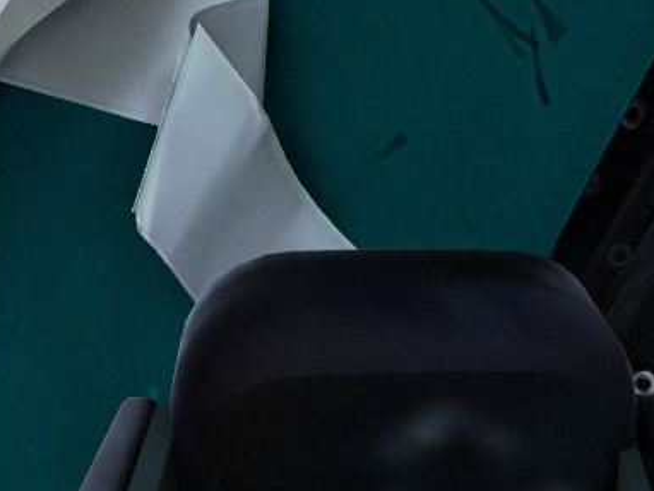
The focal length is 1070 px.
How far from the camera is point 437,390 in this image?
0.356ft

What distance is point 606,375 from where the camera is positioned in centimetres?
10.8

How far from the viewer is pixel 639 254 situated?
39.5cm

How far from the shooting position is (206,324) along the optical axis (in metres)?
0.114

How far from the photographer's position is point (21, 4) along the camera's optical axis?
28.9 cm

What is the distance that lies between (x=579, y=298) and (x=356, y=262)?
0.080 ft

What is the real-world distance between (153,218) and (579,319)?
17.0cm

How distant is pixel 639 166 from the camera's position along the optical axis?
16.16 inches

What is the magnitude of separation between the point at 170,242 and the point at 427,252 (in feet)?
0.516

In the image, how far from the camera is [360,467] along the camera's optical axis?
0.111m

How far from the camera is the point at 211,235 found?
27.6cm

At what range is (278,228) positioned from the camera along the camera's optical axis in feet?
0.972

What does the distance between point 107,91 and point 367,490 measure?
0.714 ft

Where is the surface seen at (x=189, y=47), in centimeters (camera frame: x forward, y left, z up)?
(27.0, 3.4, 4.9)

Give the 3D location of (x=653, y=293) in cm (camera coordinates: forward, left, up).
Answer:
(41.6, -12.9, -1.9)

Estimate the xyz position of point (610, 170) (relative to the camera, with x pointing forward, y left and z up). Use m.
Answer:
(0.411, -0.110, 0.029)

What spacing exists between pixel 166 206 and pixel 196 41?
0.133ft
